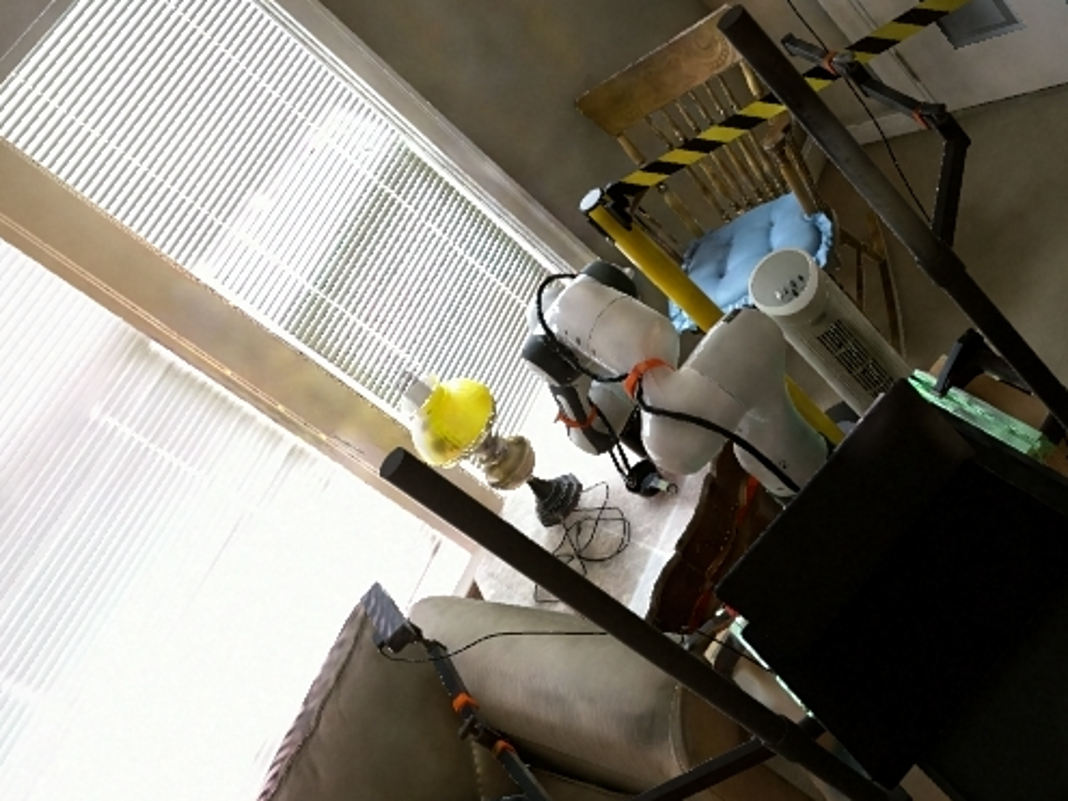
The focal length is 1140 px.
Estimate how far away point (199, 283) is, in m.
2.454
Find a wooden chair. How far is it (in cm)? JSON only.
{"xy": [682, 65], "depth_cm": 300.6}
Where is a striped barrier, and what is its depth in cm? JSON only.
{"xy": [896, 26], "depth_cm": 207.6}
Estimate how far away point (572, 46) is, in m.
3.166
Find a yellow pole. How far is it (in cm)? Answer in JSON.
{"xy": [592, 206], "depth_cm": 236.3}
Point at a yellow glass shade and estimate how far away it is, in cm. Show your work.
Location: (447, 409)
Edge pixels: (414, 445), (477, 382)
Span in pixels = √((477 − 414)² + (445 − 382)²) = 89 px
True span ≈ 18.9 cm
Depth = focal length × true span ÷ span in pixels = 1140 × 18.9 ÷ 89 = 242.1 cm
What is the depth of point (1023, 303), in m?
2.802
